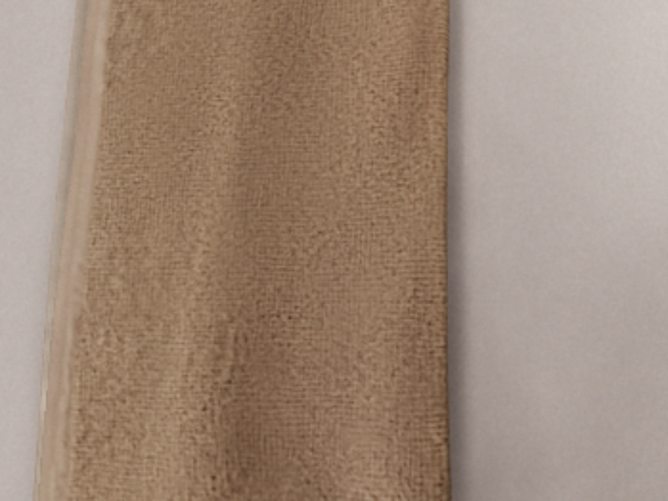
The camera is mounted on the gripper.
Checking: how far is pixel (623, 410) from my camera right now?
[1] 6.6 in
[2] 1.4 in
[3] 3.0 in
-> [1] 6.6 in
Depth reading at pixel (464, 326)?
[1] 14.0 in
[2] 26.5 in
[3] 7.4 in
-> [3] 7.4 in
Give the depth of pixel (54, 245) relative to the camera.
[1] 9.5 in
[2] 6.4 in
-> [1] 9.5 in
